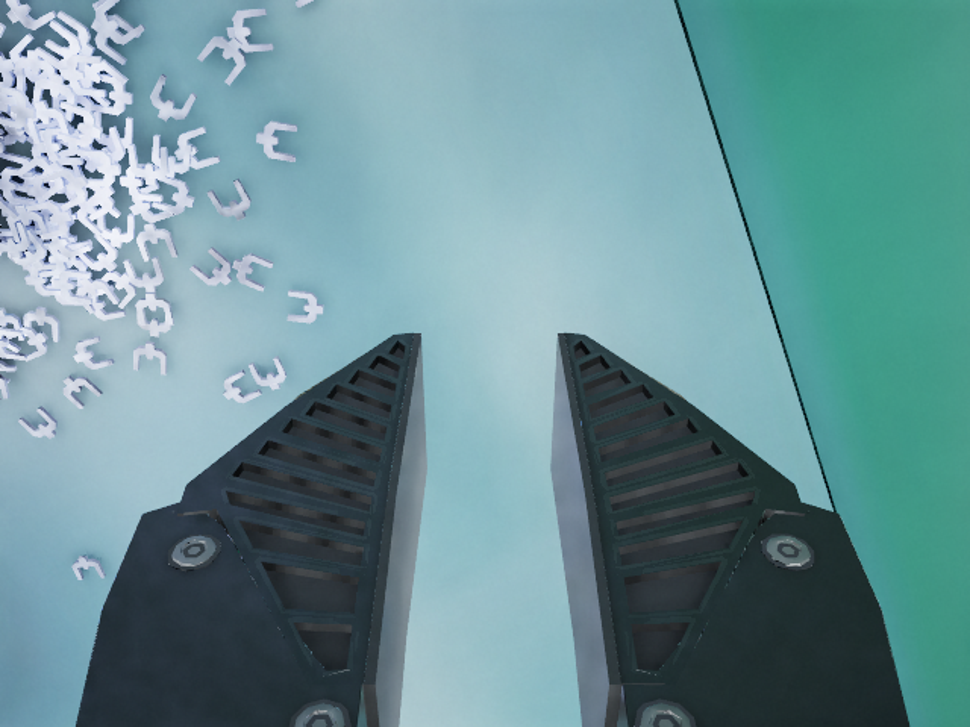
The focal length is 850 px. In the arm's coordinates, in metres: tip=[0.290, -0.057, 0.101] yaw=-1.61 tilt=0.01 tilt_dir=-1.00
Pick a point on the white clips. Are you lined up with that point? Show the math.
White clips: pixel (88, 78)
Where the gripper would land: (487, 304)
Gap right in the image ~ -0.068 m
Gap up in the image ~ 0.045 m
Image right, in the arm's axes = (cos(yaw), sin(yaw)) = (cos(-1.61), sin(-1.61)) = (-0.039, -0.999)
Image up, in the arm's axes = (-sin(yaw), cos(yaw)) = (0.999, -0.039)
Move = gap right * image right + gap up * image up = -0.068 * (-0.039, -0.999) + 0.045 * (0.999, -0.039) = (0.048, 0.066) m
Target = tip + move = (0.290, -0.057) + (0.048, 0.066) = (0.338, 0.009) m
Distance to move = sqrt(0.048**2 + 0.066**2) = 0.082 m
Lined up (within 0.02 m)? 0.082 >= 0.02, so no
